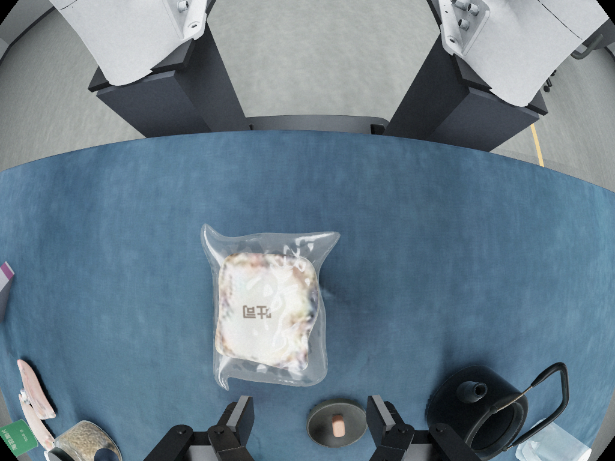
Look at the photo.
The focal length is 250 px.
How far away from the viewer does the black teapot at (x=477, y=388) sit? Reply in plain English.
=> The black teapot at (x=477, y=388) sits 15 cm from the camera.
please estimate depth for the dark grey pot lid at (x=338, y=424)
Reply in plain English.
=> The range from the camera to the dark grey pot lid at (x=338, y=424) is 18 cm.
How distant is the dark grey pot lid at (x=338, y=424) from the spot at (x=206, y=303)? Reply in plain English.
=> From the spot at (x=206, y=303) to the dark grey pot lid at (x=338, y=424) it is 16 cm.
